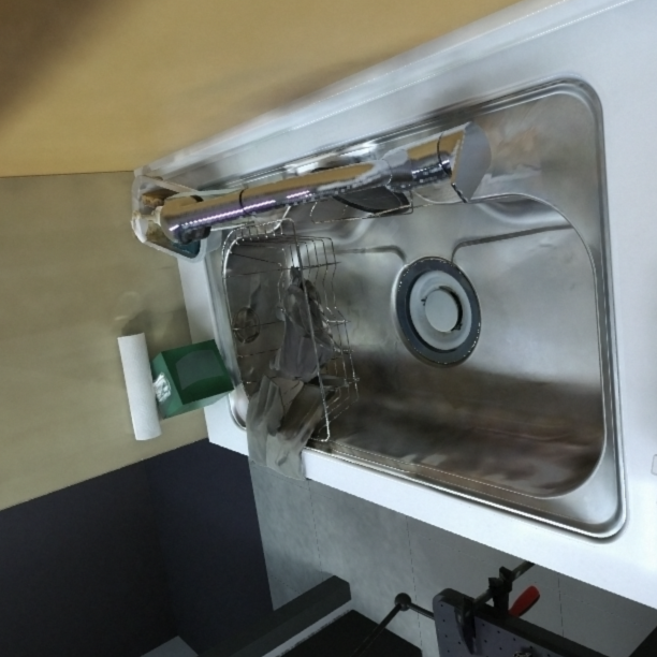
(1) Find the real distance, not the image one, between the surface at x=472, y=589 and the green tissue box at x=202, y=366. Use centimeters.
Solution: 136.9 centimetres
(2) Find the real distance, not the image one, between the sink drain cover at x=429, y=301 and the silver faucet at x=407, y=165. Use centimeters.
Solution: 45.5 centimetres
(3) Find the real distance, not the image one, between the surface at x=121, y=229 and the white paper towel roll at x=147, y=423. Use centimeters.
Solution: 40.6 centimetres
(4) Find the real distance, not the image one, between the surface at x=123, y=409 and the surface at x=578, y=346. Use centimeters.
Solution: 90.0 centimetres
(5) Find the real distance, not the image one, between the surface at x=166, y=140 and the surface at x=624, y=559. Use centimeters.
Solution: 87.1 centimetres
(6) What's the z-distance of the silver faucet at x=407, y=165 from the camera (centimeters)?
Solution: 66.9 centimetres
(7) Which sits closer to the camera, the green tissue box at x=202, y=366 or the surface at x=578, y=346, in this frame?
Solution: the surface at x=578, y=346
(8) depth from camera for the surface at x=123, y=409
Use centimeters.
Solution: 128.0 centimetres
